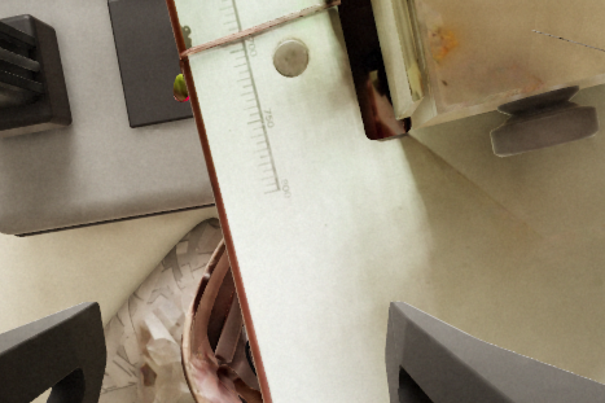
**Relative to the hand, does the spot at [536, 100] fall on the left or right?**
right

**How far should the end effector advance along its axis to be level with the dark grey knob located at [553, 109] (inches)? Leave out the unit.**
10.2

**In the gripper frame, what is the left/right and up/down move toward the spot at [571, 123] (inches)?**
6.8 to the right, 1.0 down

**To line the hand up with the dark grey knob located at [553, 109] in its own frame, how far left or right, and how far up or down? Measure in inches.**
6.5 to the right, 0.8 down

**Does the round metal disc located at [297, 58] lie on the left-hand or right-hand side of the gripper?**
right

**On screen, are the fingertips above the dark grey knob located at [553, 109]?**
no

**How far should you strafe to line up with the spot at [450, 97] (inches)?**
3.7 to the right

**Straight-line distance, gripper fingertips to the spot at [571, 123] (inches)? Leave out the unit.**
11.9

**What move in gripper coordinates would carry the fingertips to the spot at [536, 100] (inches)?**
6.1 to the right, 0.6 down, 10.3 forward

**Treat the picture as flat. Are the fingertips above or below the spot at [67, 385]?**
above

